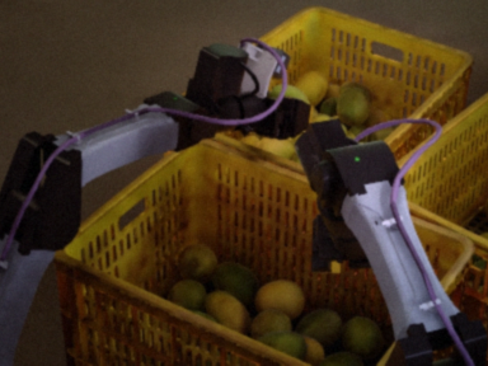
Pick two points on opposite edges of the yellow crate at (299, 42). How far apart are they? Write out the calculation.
Physical size ≈ 38.1 cm
Edge pixels: (264, 35), (466, 99)
Size in the image = sqrt((466 - 264)^2 + (99 - 35)^2) = 212 px
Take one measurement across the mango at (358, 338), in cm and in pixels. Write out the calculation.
Physical size ≈ 6.2 cm
Edge pixels: (342, 338), (382, 338)
Size in the image = 382 - 342 = 40 px
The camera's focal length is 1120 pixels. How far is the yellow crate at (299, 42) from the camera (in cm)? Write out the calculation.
Depth = focal length * physical size / size in the image = 1120 * 38.1 / 212 = 201.3 cm
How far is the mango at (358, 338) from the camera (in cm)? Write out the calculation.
Depth = focal length * physical size / size in the image = 1120 * 6.2 / 40 = 173.6 cm
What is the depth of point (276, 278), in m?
1.810
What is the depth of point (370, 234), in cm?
116.5
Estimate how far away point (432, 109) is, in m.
1.890
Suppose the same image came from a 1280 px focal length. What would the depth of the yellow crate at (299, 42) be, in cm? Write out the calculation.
Depth = focal length * physical size / size in the image = 1280 * 38.1 / 212 = 230.0 cm
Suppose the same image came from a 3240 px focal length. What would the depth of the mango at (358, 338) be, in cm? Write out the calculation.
Depth = focal length * physical size / size in the image = 3240 * 6.2 / 40 = 502.2 cm
